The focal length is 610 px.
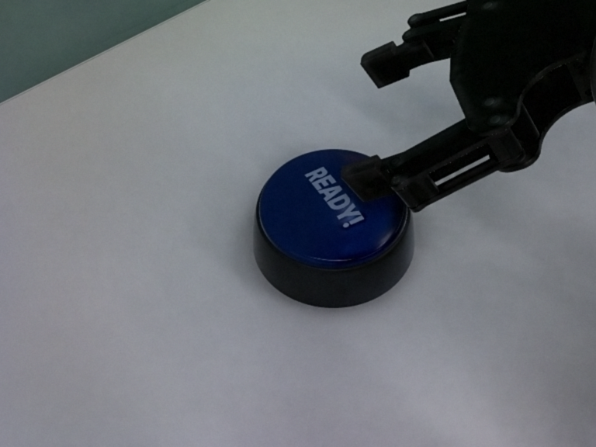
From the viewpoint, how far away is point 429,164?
0.231m

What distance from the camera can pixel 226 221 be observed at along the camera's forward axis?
1.135 ft

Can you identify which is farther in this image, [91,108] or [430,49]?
[91,108]

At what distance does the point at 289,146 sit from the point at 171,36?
14.8 centimetres

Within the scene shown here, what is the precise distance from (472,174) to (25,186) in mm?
268

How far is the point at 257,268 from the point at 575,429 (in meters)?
0.170

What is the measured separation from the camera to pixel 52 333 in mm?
309

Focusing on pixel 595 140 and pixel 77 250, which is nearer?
pixel 77 250

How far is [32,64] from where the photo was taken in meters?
0.419

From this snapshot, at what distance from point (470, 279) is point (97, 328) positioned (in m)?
0.192

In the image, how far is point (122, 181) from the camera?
369mm

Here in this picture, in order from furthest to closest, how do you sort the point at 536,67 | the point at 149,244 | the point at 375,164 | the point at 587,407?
the point at 149,244 > the point at 587,407 > the point at 375,164 > the point at 536,67

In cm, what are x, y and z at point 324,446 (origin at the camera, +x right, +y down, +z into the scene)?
(1.2, 9.8, 26.7)

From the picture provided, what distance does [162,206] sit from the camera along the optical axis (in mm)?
356

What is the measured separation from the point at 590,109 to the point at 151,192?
28.0 centimetres

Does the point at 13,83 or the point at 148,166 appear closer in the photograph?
the point at 148,166

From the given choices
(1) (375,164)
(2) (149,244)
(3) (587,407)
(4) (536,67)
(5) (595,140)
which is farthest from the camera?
(5) (595,140)

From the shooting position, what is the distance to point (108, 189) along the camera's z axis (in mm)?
365

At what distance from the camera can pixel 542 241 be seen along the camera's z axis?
32.6 cm

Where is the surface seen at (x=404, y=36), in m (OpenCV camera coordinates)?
(0.051, -0.090, 0.292)

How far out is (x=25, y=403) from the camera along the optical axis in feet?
0.943

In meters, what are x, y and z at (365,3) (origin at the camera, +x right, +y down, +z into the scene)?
(0.052, -0.169, 0.468)

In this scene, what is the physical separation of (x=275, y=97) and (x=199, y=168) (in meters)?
0.076
